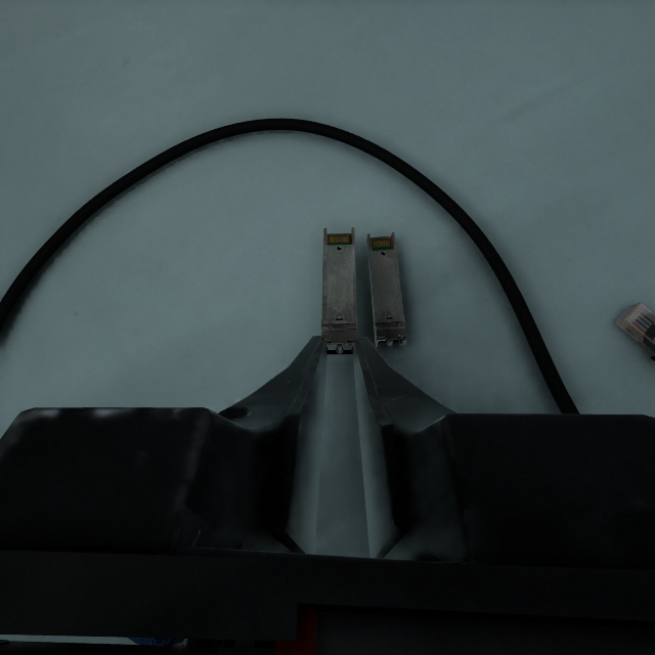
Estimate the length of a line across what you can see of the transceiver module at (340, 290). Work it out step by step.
True span ≈ 1.3 cm
Opposite edges: (322, 290), (355, 290)
Apparent span = 355 − 322 = 33 px
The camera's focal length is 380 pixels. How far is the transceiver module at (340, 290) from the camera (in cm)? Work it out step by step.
Depth = focal length × true span / apparent span = 380 × 1.3 / 33 = 15.0 cm
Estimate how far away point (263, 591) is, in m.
0.026
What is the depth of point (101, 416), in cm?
3.6
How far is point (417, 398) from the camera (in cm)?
8.6
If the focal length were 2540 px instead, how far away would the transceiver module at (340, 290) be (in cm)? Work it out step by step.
Depth = focal length × true span / apparent span = 2540 × 1.3 / 33 = 100.1 cm
